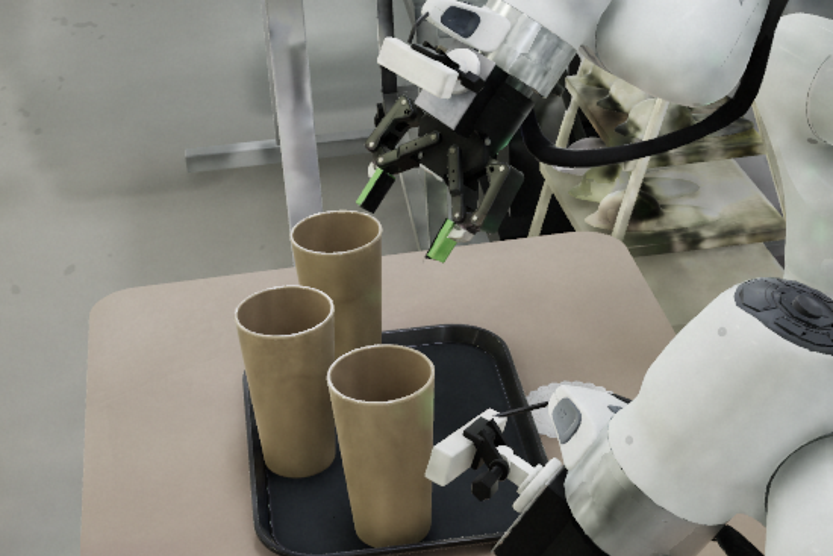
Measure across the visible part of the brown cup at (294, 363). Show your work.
True size: about 17.4 cm
Edges: (278, 286), (318, 472)
Size in pixels = sqrt((318 - 278)^2 + (472 - 286)^2) = 190 px
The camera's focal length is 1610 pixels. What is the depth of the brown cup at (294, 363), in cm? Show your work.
Depth = focal length * true size / size in pixels = 1610 * 17.4 / 190 = 147.4 cm
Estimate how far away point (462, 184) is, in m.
1.374
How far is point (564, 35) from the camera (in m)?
1.348
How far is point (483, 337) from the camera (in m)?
1.639
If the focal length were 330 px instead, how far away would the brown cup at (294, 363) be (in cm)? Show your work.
Depth = focal length * true size / size in pixels = 330 * 17.4 / 190 = 30.2 cm
